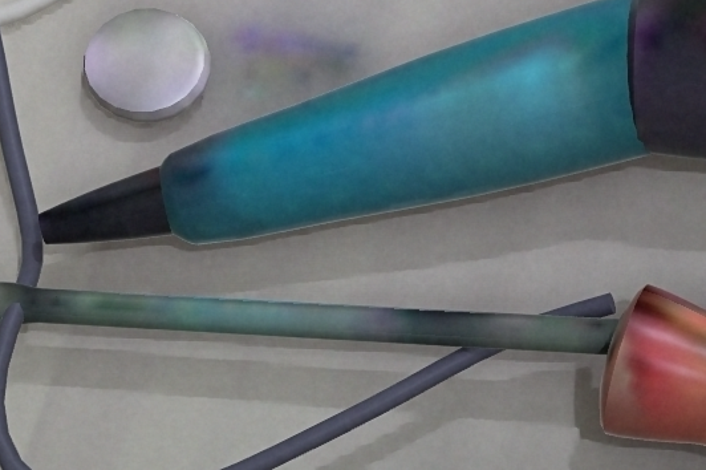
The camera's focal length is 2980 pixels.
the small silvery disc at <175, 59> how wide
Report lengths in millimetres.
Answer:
20 mm
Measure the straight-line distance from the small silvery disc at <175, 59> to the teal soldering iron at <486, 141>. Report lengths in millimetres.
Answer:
55 mm
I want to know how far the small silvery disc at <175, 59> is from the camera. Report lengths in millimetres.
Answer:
453 mm
